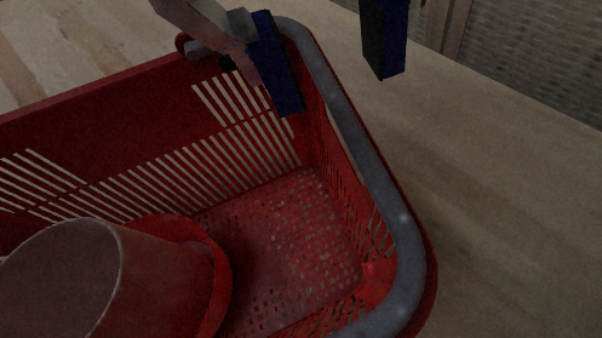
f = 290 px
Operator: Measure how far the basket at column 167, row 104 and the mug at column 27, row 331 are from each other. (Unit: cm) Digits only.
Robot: 15.3
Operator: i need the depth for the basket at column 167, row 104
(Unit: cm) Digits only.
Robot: 21.9
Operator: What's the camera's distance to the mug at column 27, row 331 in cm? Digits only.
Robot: 21.5
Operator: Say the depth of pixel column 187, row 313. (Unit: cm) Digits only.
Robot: 23.0
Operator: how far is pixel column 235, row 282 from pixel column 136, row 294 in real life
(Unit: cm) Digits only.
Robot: 9.5
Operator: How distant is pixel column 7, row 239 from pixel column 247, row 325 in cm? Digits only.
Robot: 18.2
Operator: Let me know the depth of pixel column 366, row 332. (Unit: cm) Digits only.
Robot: 9.3
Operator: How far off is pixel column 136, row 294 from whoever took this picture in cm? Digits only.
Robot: 18.8
